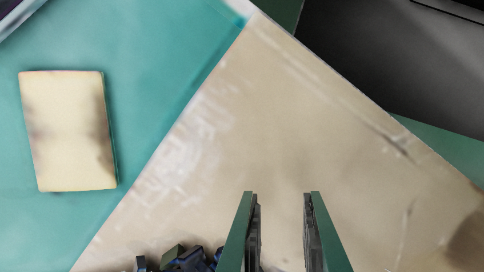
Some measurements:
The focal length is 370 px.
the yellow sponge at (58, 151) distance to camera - 8 inches
